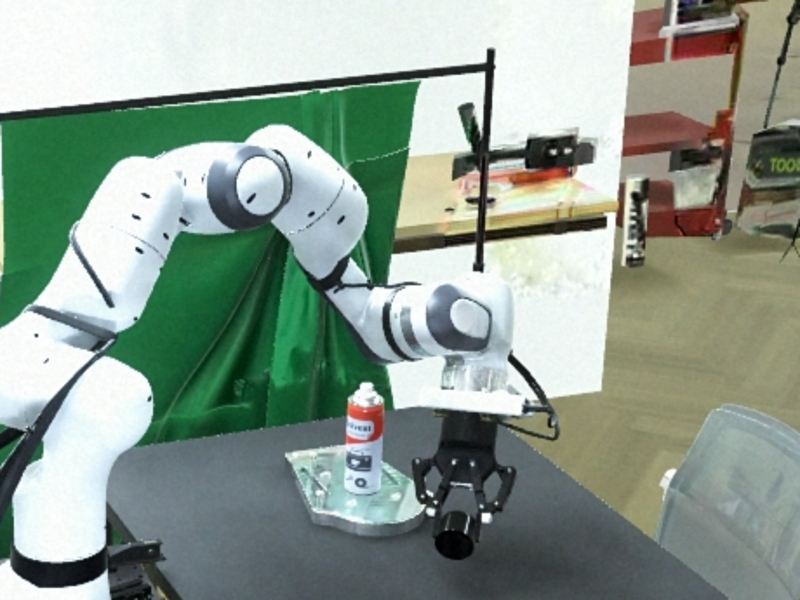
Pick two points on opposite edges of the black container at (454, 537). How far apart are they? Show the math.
Actual size ≈ 6.8 cm
Endpoints: (454, 509), (454, 560)
Size in pixels = 560 - 509 = 51 px
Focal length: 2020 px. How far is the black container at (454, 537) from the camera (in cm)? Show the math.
Depth = focal length · actual size / size in pixels = 2020 · 6.8 / 51 = 269.3 cm
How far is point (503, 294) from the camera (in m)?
2.697
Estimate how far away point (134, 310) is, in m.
2.361
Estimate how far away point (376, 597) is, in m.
2.708
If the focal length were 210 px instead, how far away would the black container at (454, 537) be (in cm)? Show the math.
Depth = focal length · actual size / size in pixels = 210 · 6.8 / 51 = 28.0 cm
